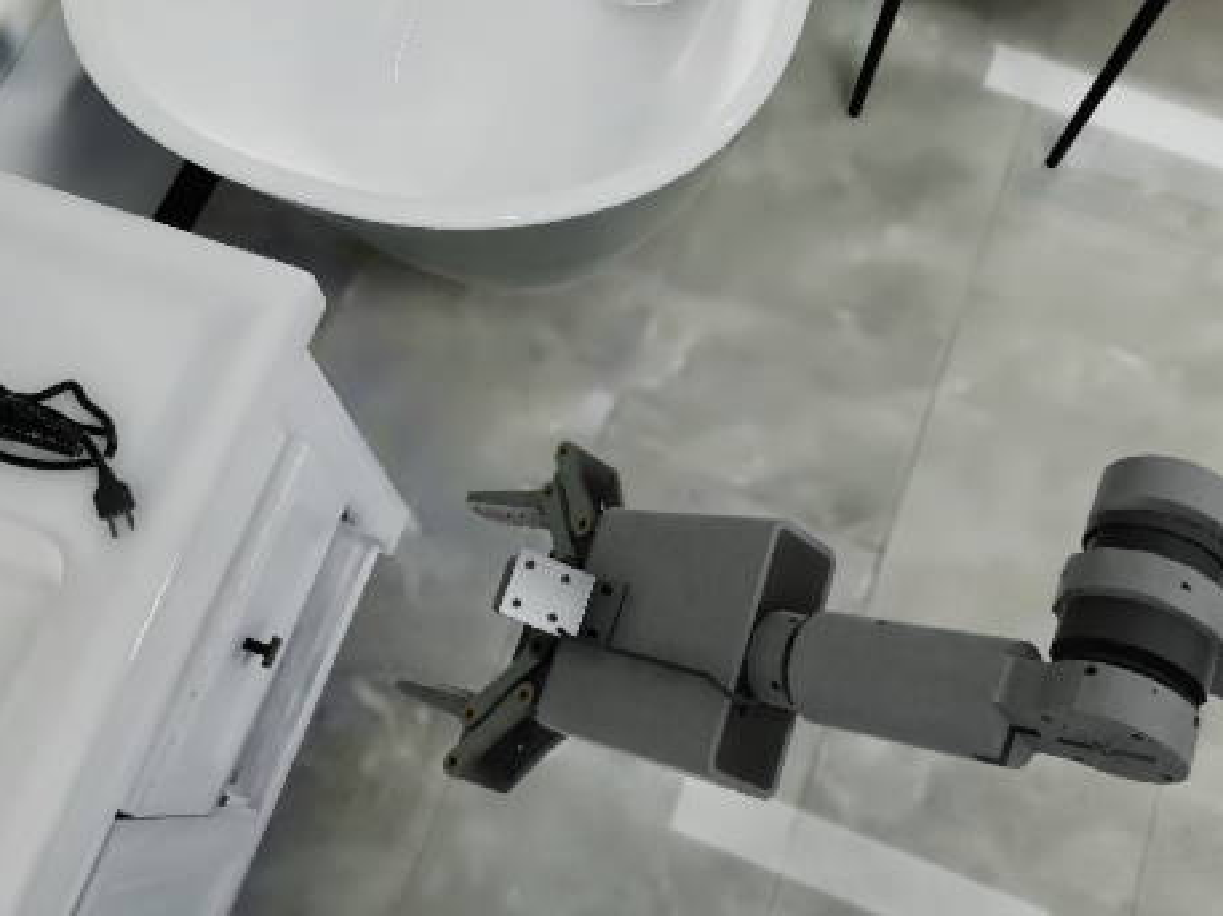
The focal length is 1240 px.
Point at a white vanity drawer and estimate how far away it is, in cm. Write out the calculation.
Location: (279, 530)
Endpoints: (163, 817), (322, 465)
Span in pixels = √((322 - 163)² + (817 - 465)²) = 386 px
Physical span ≈ 29.6 cm
Depth = focal length · physical span / span in pixels = 1240 · 29.6 / 386 = 95.1 cm
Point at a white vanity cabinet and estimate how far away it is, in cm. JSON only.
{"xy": [161, 895], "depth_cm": 105.7}
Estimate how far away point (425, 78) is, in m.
1.688
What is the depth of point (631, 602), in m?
0.490
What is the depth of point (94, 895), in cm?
89.0
